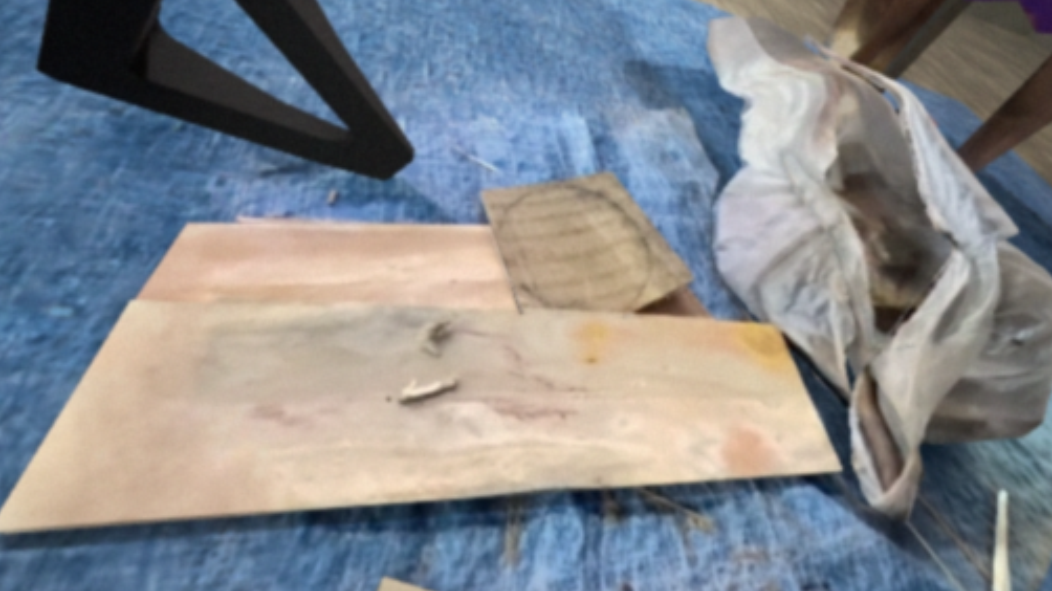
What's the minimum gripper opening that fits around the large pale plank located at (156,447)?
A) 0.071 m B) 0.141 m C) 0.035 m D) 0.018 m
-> B
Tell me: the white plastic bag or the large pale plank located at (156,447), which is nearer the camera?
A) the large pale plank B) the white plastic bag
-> A
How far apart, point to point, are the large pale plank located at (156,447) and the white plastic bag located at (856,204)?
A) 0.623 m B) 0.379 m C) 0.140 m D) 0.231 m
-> A
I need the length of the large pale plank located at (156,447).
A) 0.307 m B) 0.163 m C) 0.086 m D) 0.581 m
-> D
